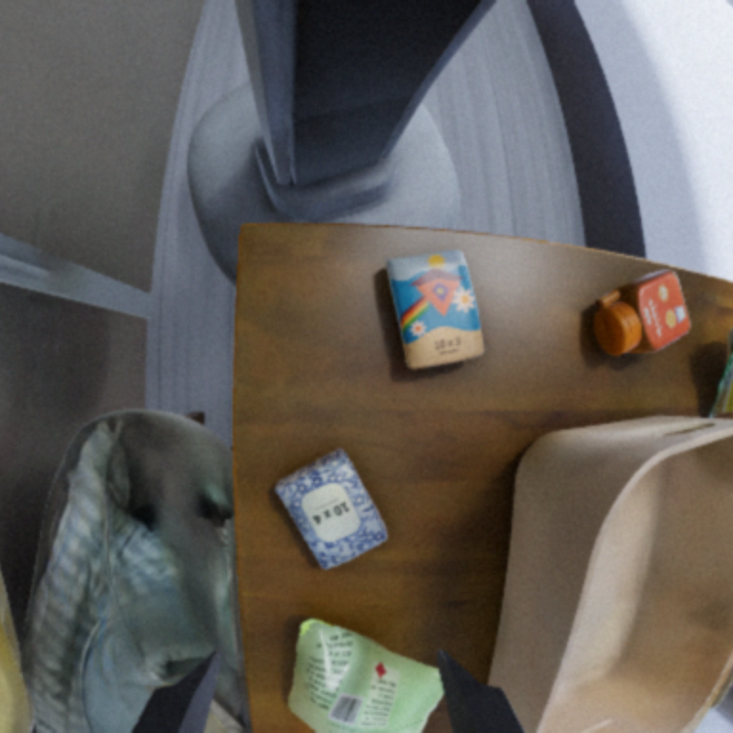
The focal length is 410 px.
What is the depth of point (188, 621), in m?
0.34
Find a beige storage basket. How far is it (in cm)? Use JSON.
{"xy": [634, 617], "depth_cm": 26.3}
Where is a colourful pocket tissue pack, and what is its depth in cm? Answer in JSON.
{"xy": [426, 304], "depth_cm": 23.1}
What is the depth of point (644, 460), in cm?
14.0
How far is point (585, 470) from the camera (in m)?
0.18
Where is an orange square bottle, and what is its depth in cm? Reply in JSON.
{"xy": [667, 321], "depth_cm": 22.2}
